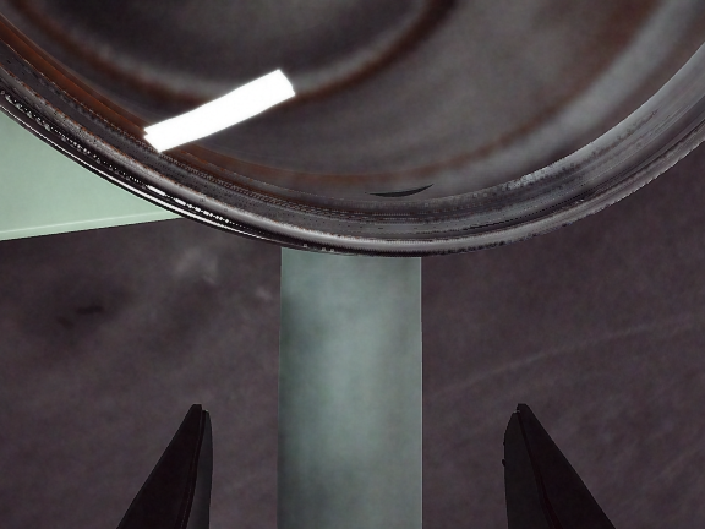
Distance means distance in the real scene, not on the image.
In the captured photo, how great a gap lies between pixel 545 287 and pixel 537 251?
0.019 m

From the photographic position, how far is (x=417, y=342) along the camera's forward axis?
13.2 cm

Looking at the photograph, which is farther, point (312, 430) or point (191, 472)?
point (312, 430)

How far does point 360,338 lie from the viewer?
123mm

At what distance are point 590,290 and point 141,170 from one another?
0.290 metres

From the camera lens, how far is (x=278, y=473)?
144 mm

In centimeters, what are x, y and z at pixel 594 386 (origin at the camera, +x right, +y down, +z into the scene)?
(12.1, 6.1, 35.1)

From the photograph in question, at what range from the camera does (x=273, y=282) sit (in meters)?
0.250

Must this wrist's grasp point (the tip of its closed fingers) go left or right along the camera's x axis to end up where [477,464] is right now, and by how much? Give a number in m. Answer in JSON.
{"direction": "right", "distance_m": 0.058}

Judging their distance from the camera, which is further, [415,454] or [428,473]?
[428,473]

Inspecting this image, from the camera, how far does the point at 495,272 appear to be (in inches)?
11.70

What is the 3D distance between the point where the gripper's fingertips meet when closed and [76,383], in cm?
14.8

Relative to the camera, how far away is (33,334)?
216 mm

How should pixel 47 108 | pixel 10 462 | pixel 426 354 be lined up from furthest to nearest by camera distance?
pixel 426 354, pixel 10 462, pixel 47 108

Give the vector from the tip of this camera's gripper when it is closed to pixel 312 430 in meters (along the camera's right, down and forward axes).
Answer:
(-0.009, 0.005, 0.015)

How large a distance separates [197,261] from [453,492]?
0.176 metres

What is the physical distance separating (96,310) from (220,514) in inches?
4.03

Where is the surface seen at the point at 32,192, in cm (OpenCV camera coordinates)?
(-7.2, -1.6, 15.1)

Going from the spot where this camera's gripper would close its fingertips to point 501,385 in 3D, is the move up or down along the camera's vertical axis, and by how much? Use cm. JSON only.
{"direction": "down", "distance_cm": 2.9}

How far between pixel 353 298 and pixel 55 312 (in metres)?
0.137

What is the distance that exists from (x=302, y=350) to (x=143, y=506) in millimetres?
42

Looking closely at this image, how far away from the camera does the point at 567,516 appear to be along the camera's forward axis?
0.310ft

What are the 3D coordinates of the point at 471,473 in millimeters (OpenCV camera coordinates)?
(57, 99, 330)

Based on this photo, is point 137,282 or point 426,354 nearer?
point 137,282

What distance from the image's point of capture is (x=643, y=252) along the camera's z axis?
13.22 inches

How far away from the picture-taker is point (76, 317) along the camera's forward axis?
0.221 meters

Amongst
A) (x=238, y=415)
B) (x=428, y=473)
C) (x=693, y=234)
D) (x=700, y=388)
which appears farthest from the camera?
(x=700, y=388)
